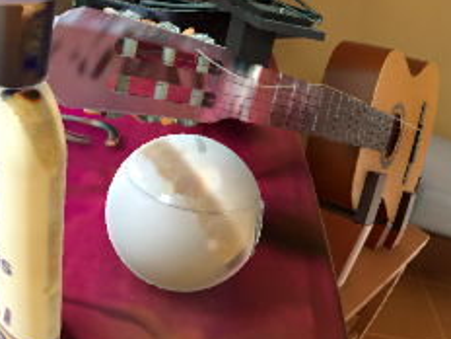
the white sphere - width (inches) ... 4
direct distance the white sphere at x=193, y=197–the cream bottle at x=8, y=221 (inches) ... 5
